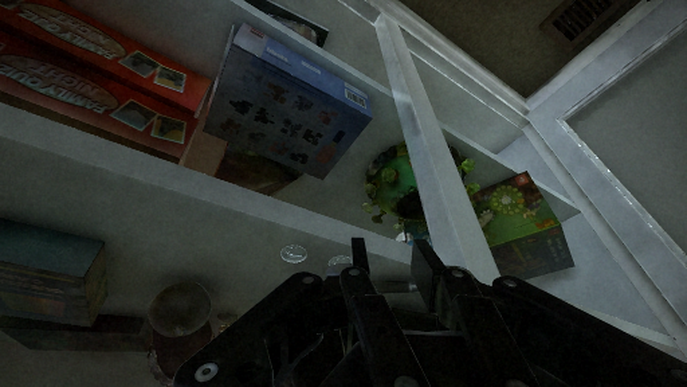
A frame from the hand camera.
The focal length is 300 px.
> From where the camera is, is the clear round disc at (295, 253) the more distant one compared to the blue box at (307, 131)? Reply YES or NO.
NO
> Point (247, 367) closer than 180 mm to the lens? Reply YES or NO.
YES
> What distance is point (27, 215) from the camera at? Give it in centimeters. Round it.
Looks like 18 cm.
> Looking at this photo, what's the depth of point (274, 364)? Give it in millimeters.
Close to 97 mm.
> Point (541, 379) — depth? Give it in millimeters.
That's 76 mm.
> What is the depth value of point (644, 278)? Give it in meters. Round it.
It's roughly 0.54 m from the lens.
